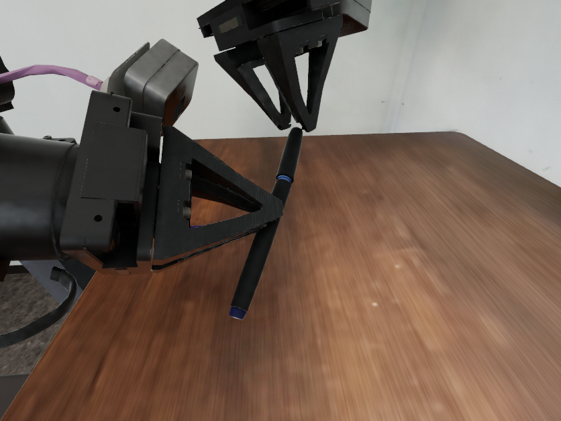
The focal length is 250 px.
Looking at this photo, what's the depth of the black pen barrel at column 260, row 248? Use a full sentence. The black pen barrel at column 260, row 248 sits 156 mm from the camera.
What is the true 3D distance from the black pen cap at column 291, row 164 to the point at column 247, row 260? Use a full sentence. The actual distance between the black pen cap at column 291, row 164 and the point at column 247, row 260 is close to 79 mm.
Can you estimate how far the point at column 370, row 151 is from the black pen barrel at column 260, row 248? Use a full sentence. Taking depth into account, the black pen barrel at column 260, row 248 and the point at column 370, row 151 are 384 mm apart.
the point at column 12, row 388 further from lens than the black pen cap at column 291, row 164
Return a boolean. True
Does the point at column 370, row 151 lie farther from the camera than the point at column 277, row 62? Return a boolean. True
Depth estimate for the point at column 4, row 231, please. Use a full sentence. Judging by eye, the point at column 4, row 231 is 98 mm from the camera.
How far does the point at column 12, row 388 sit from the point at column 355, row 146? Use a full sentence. The real-world distance between the point at column 355, row 146 and the point at column 12, row 388 is approximately 728 mm.
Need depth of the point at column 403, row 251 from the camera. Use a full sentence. Along the camera's viewing axis, the point at column 403, row 251 is 270 mm out.
